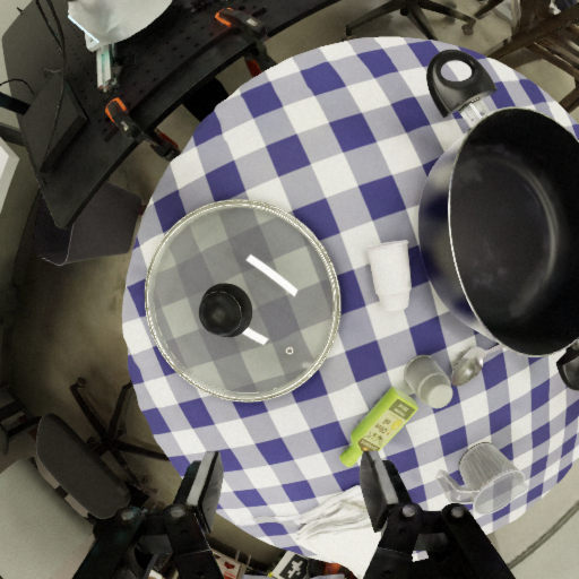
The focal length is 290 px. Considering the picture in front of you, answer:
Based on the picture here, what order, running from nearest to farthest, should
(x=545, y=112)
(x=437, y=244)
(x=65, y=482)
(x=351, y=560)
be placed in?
(x=437, y=244) < (x=545, y=112) < (x=351, y=560) < (x=65, y=482)

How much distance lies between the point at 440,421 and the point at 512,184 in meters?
0.327

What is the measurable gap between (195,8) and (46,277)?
1574 millimetres

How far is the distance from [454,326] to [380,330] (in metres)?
0.095

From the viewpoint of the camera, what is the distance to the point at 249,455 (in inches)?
14.23

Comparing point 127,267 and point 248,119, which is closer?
point 248,119

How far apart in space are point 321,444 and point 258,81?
1.582 ft

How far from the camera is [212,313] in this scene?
0.274m

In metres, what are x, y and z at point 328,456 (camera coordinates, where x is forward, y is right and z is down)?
(0.348, 0.053, 0.229)

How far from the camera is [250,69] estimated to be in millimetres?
407

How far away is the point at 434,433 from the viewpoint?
32.8cm

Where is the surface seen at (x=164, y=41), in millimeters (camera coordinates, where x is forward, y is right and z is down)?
(287, -185, -368)

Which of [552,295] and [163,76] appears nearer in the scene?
[552,295]

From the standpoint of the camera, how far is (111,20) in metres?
0.212

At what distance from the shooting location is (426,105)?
0.926ft

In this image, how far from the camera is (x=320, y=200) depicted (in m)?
0.313

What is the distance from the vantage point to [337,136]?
0.989 feet
